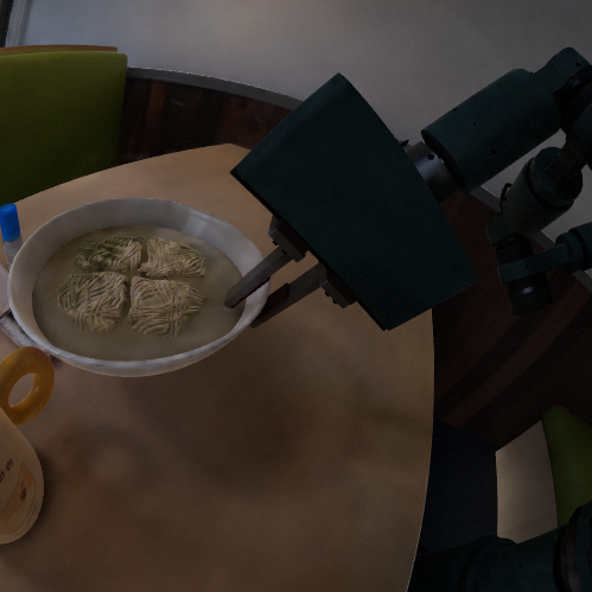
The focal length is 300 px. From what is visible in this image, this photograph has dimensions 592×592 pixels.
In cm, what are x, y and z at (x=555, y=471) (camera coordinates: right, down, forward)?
(109.4, 70.0, 77.6)

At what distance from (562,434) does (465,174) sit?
1452 millimetres

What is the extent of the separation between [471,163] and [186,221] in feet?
0.84

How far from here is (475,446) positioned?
4.103 ft

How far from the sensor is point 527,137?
0.386 feet

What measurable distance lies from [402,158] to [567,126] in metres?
0.12

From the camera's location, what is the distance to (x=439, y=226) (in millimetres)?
156

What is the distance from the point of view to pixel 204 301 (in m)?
0.23

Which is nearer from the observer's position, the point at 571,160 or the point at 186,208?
the point at 571,160

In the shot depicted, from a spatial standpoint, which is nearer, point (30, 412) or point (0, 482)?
point (0, 482)

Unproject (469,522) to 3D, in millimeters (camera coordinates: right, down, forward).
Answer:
(772, 959, 902)

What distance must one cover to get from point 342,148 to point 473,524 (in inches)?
59.46

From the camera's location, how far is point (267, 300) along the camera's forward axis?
0.739 feet

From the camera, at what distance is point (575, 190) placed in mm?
167

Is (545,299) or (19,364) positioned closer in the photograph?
(19,364)

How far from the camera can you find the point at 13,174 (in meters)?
0.64

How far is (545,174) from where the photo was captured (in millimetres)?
178

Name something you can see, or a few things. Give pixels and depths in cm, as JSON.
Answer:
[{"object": "noodles", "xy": [150, 299], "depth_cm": 20.3}, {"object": "white bowl", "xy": [33, 310], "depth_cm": 15.6}]
